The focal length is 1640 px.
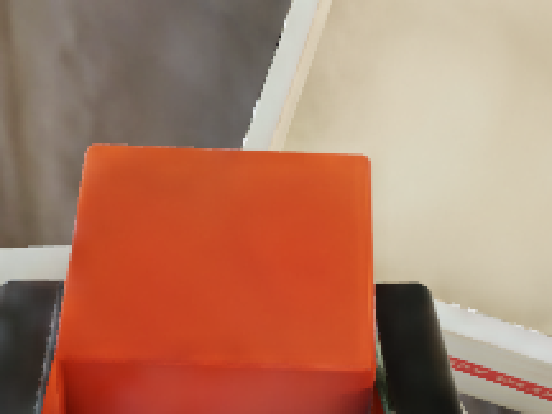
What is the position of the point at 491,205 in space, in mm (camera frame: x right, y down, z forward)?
(45, 0, 341)

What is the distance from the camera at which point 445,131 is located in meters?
0.34

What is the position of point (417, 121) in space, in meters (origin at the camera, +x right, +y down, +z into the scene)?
(0.029, -0.018, 0.345)

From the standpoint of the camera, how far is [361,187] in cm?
16.1

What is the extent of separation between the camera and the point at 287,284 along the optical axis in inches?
5.96

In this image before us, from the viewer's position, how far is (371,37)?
0.35m

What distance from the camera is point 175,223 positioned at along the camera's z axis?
0.16 metres

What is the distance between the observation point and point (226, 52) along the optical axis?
35.0 centimetres

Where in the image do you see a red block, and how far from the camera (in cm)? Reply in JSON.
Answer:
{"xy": [228, 300], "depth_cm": 15.0}

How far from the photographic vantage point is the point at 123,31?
35.0 centimetres

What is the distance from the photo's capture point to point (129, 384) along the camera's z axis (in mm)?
147

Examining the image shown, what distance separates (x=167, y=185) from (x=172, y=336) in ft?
0.07
